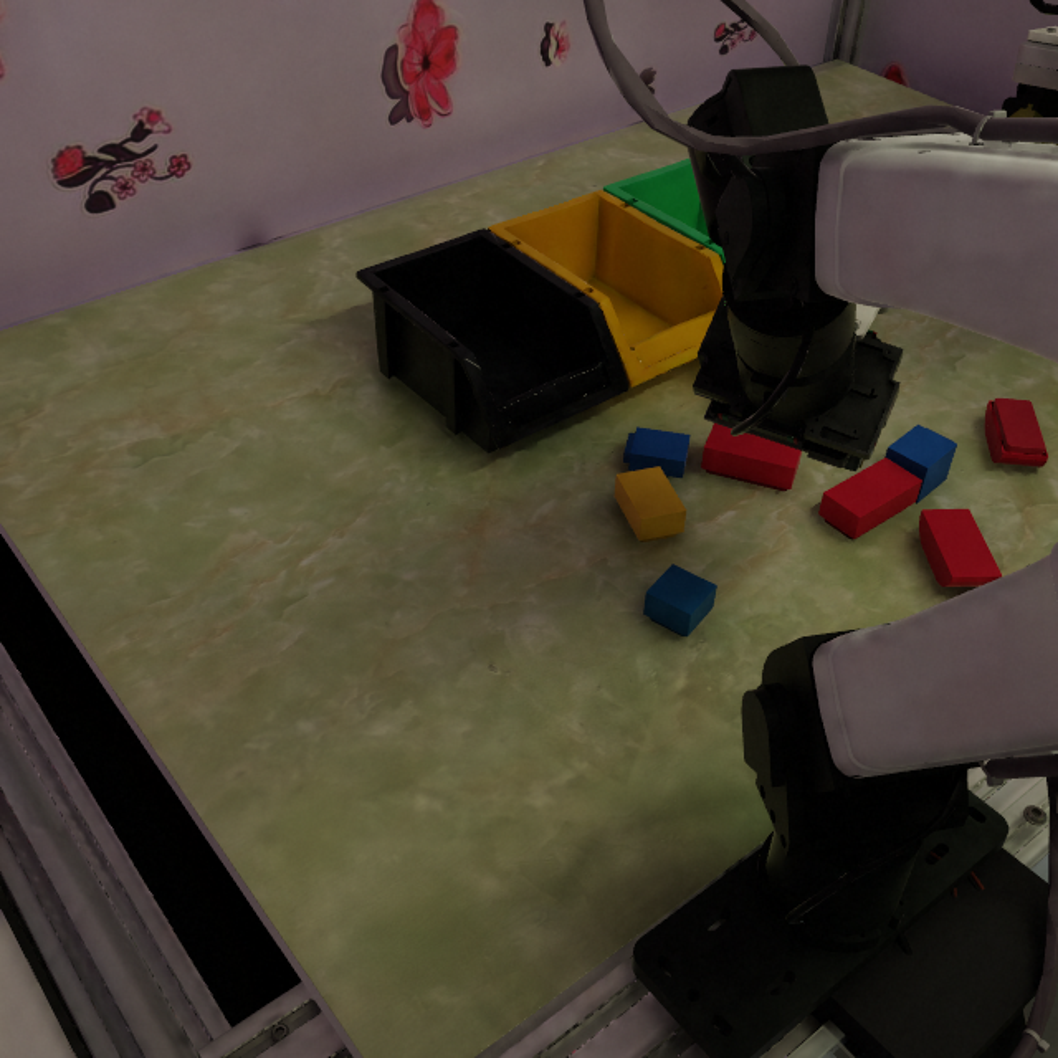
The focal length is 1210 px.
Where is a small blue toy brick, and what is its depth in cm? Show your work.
Position in the image: (678, 602)
Opposite edges: (651, 585), (706, 614)
Apparent size = √((706 - 651)² + (614 - 585)²) = 62 px
True size ≈ 3.8 cm
Distance from the camera = focal length · true size / apparent size = 1210 · 3.8 / 62 = 74.2 cm
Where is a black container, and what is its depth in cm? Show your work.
Position in the image: (514, 379)
Opposite edges: (385, 376), (591, 298)
Apparent size = √((591 - 385)² + (376 - 298)²) = 220 px
True size ≈ 16.9 cm
Distance from the camera = focal length · true size / apparent size = 1210 · 16.9 / 220 = 93.0 cm
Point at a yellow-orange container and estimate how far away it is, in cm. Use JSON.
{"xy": [624, 260], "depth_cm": 100.3}
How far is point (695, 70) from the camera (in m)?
1.35
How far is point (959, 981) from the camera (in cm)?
55.3
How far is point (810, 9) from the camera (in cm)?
141.5
